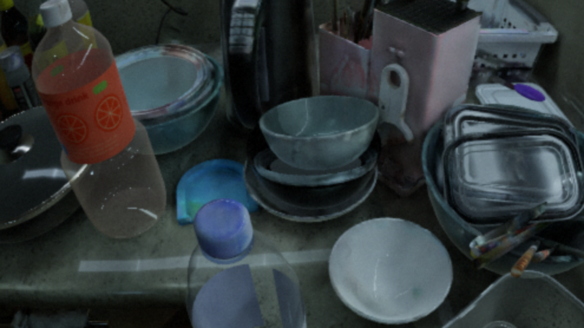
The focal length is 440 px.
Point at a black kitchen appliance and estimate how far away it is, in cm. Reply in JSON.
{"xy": [288, 71], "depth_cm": 61.1}
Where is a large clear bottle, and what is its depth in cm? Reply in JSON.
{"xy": [123, 202], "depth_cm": 47.5}
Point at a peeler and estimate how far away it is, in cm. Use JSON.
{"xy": [389, 112], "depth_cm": 53.9}
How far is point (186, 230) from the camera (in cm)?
53.8
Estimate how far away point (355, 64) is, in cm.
55.9
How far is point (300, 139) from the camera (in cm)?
47.7
